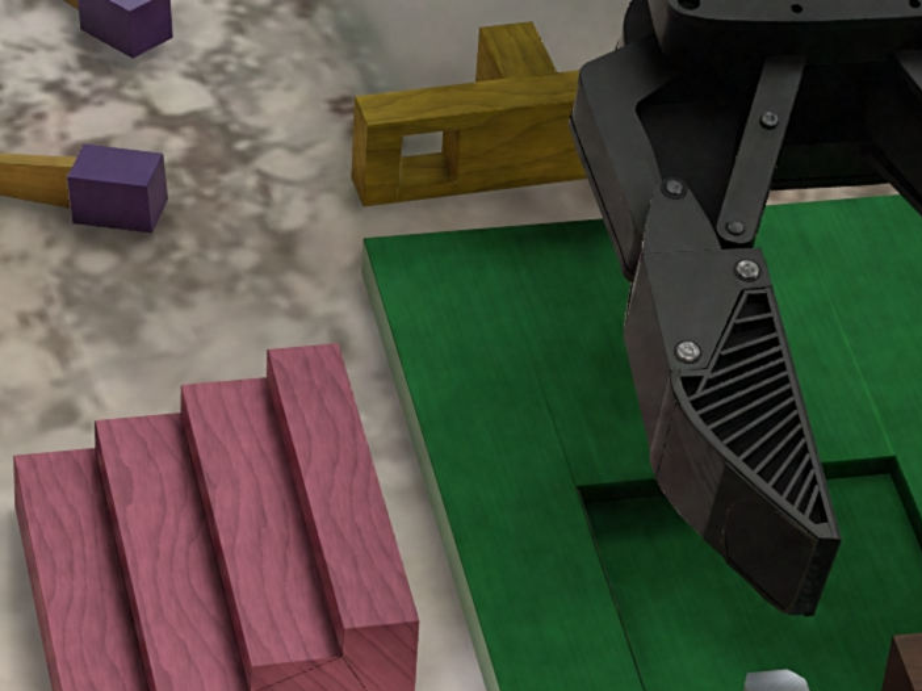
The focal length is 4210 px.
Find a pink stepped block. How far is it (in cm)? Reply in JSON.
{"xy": [172, 611], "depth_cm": 88.5}
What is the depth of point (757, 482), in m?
0.782
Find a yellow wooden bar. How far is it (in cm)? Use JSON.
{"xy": [522, 89], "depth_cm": 102.4}
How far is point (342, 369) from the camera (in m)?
0.921
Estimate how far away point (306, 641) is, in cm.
87.1
